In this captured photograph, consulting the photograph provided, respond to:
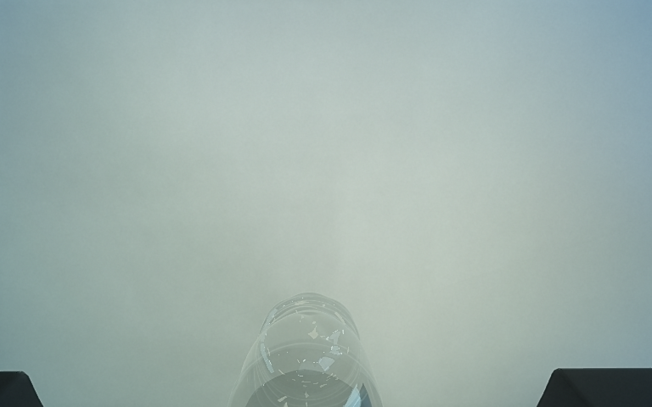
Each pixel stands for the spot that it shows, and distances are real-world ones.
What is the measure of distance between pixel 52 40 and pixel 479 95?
25.3 centimetres

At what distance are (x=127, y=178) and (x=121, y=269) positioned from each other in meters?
0.054

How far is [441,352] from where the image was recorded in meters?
0.257

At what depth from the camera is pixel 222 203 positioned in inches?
9.93

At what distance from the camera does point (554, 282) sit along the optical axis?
0.258 meters

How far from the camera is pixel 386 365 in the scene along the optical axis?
25.6cm

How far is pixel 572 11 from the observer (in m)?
0.256

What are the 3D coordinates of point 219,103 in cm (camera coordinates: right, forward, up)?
(-6.3, 25.1, 5.9)

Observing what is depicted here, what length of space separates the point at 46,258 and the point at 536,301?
0.293 metres

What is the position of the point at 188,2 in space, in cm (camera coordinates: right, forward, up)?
(-8.1, 25.0, 11.8)

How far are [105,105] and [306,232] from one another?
0.139m

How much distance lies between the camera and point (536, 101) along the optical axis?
25.6 cm

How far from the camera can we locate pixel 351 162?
25.4 cm

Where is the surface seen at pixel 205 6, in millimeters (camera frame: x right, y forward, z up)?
(-71, 250, 116)

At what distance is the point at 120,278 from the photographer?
0.251 m

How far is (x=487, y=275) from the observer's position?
0.843 ft

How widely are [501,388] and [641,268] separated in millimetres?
112
